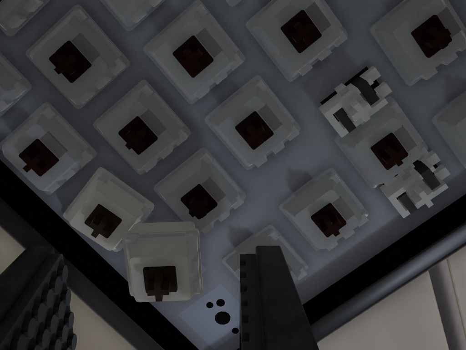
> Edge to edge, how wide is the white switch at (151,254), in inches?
Approx. 0.6 inches.
